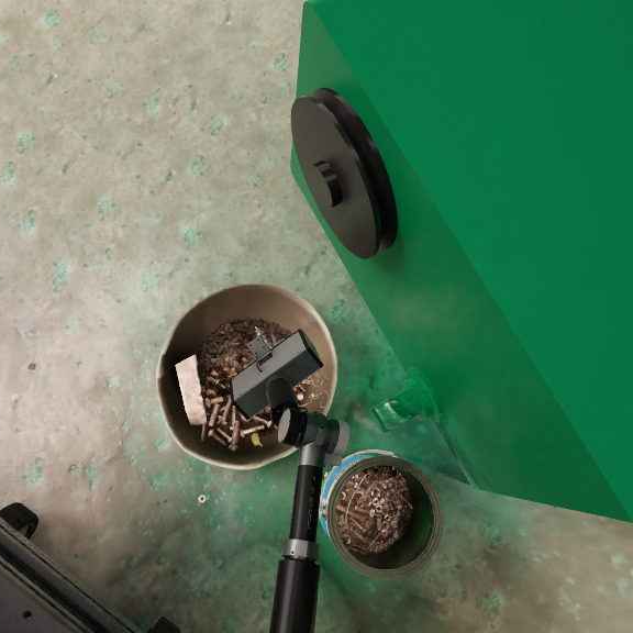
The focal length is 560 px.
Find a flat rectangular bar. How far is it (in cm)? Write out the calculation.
Pixel: (188, 366)
Endpoints: (185, 359), (196, 425)
Size in pixels = √((196 - 185)² + (425 - 359)²) = 67 px
True size ≈ 12.5 cm
Distance = focal length × true size / size in pixels = 560 × 12.5 / 67 = 104.5 cm
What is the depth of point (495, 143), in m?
0.580
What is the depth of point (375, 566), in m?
0.945
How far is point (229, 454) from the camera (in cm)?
103.1
